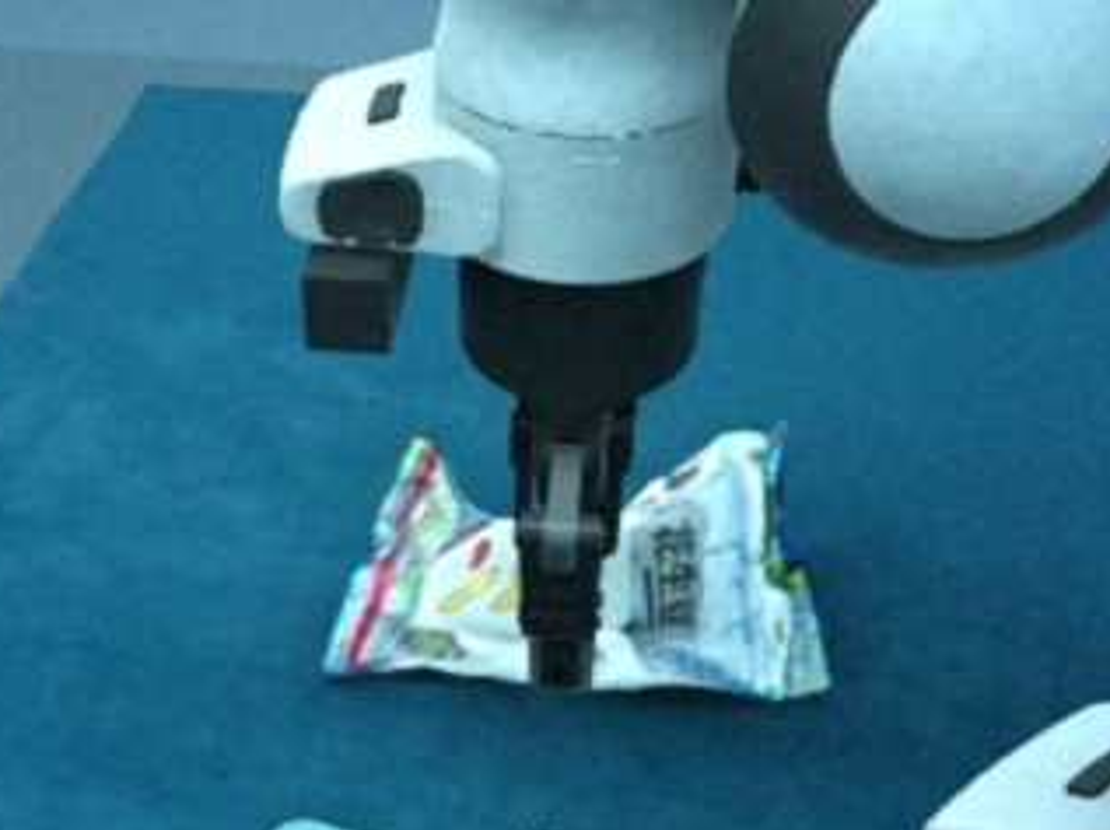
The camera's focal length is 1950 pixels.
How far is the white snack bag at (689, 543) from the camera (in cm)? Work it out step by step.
Actual size ≈ 9.4 cm
Endpoints: (679, 462), (709, 686)
Size in pixels = √((709 − 679)² + (686 − 462)²) = 226 px
Distance = focal length × actual size / size in pixels = 1950 × 9.4 / 226 = 81.1 cm
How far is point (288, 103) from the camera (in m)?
1.190
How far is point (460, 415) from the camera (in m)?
0.961
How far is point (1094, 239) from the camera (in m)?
1.054
